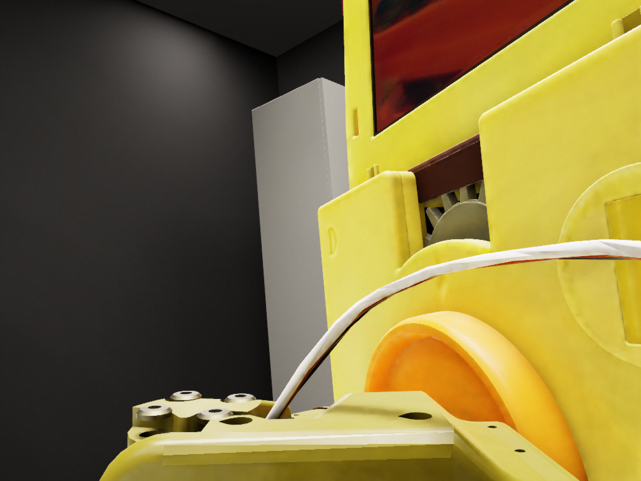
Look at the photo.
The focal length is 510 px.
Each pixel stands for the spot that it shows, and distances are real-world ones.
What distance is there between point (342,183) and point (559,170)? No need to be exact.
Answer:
approximately 199 cm
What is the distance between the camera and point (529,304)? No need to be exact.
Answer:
approximately 12 cm
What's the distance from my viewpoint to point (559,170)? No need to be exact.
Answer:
approximately 11 cm
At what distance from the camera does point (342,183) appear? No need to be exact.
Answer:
approximately 210 cm
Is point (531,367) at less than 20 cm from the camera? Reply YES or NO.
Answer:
YES
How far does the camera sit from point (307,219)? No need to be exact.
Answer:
approximately 213 cm
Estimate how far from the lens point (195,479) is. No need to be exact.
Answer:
approximately 6 cm
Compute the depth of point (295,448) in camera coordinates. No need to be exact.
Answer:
approximately 6 cm
